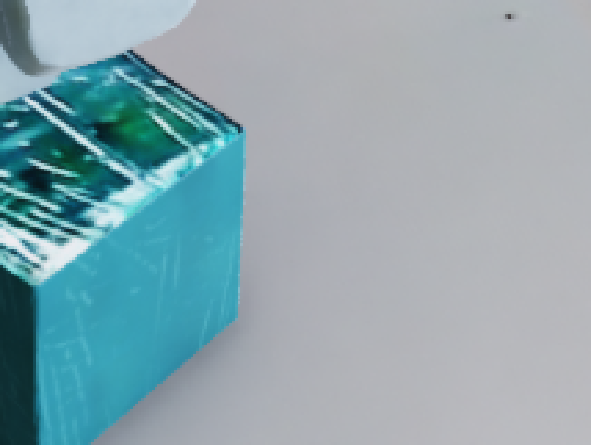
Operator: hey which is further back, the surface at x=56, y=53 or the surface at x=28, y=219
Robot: Measured from the camera, the farther of the surface at x=56, y=53 and the surface at x=28, y=219 is the surface at x=28, y=219.
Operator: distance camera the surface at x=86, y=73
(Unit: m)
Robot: The surface at x=86, y=73 is at a depth of 1.3 m.
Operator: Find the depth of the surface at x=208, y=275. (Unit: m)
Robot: The surface at x=208, y=275 sits 1.4 m from the camera.
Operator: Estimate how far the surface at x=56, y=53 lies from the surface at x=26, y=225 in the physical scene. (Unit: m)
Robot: The straight-line distance between the surface at x=26, y=225 and the surface at x=56, y=53 is 0.4 m.
